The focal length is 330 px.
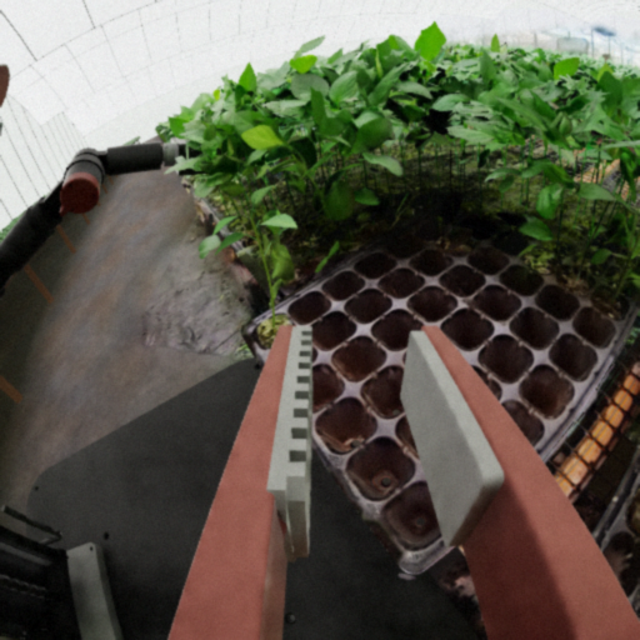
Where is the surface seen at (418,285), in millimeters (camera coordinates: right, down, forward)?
(100, -35, 323)

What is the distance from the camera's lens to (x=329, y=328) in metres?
0.319

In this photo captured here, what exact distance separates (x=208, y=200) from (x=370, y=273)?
475mm

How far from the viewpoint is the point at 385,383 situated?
0.855 ft

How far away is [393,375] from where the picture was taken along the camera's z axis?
0.259m

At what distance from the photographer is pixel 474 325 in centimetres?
27.2

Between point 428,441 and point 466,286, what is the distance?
0.980 feet

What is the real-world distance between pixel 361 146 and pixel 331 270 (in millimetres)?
139

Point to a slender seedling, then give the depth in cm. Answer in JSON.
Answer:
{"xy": [210, 243], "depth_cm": 27.9}

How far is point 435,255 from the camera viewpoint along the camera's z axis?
13.33 inches

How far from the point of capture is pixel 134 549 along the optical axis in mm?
306

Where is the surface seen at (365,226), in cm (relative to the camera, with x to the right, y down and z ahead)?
(5.8, -11.8, 39.9)

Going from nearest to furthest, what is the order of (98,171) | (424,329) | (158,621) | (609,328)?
(424,329)
(609,328)
(158,621)
(98,171)

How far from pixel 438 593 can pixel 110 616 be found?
1.272 feet

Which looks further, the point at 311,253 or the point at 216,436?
the point at 216,436

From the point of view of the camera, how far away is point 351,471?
0.207m

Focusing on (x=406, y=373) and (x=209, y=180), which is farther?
(x=209, y=180)

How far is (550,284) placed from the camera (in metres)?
0.257
